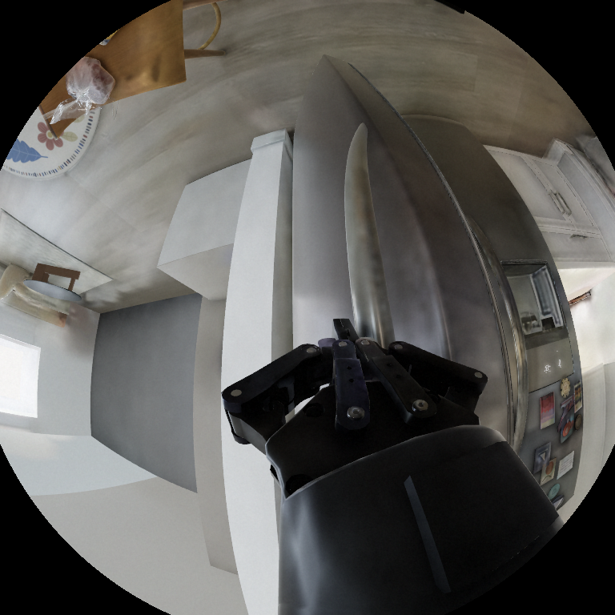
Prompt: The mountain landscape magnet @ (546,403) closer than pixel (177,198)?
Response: Yes

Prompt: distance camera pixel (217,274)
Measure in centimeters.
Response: About 116.6cm

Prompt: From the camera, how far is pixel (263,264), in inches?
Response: About 27.7in

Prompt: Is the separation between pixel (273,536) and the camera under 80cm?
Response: Yes

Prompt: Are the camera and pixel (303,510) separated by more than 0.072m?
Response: No

